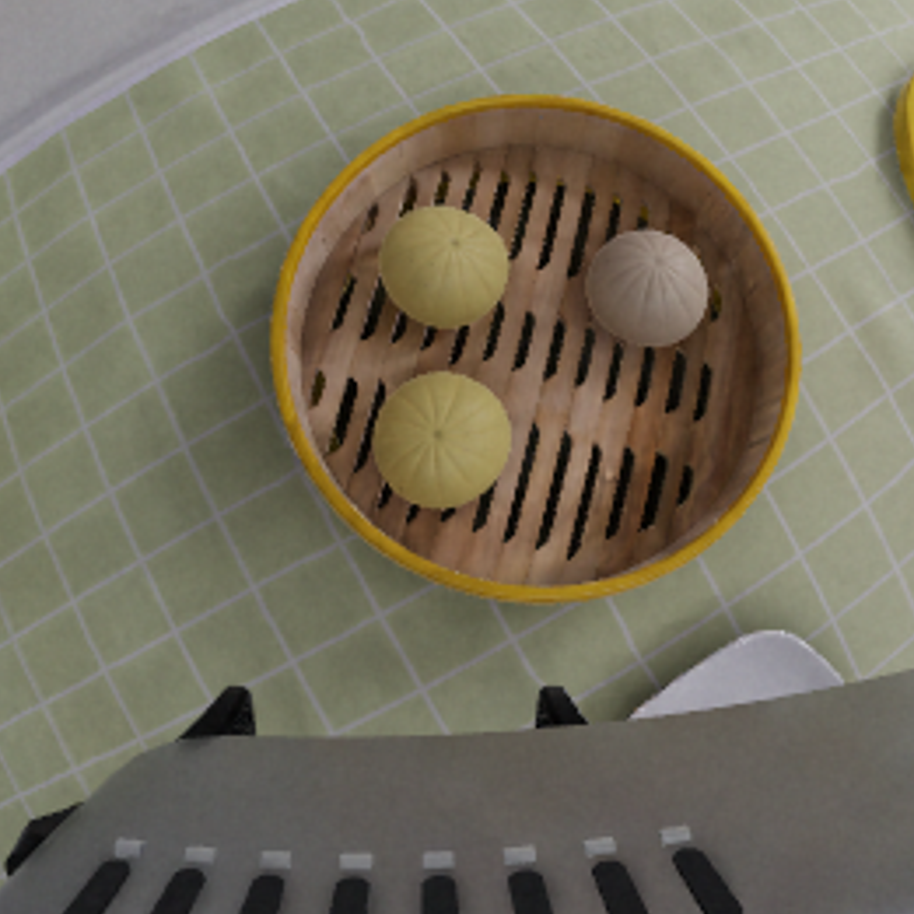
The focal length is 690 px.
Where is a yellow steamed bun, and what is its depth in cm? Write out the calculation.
Location: (432, 449)
Opposite edges: (392, 488), (489, 391)
Size in pixels = √((489 − 392)² + (488 − 391)²) = 137 px
True size ≈ 5.3 cm
Distance from the camera = focal length × true size / size in pixels = 690 × 5.3 / 137 = 26.7 cm
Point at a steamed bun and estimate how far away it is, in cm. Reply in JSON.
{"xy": [670, 302], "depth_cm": 26.3}
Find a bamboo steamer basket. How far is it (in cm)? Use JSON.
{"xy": [453, 162], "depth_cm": 31.4}
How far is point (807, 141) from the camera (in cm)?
33.8
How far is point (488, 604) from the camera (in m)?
0.307
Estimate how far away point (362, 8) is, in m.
0.366
